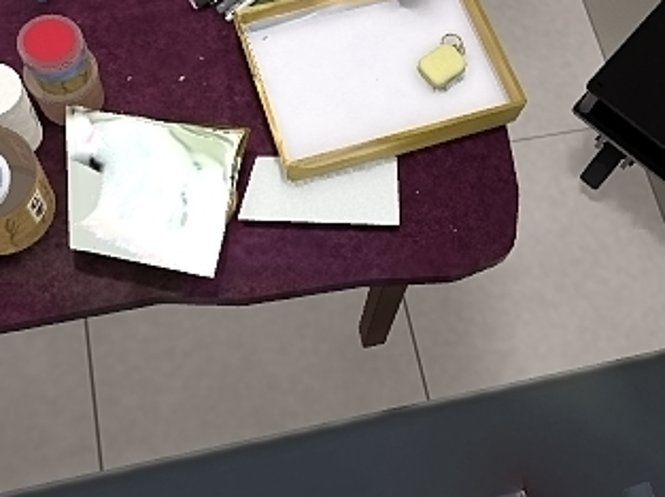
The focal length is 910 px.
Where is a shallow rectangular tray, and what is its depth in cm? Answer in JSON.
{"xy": [330, 92], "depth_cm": 114.2}
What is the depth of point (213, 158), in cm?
102.5
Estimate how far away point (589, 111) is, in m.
1.72
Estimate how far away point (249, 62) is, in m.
1.10
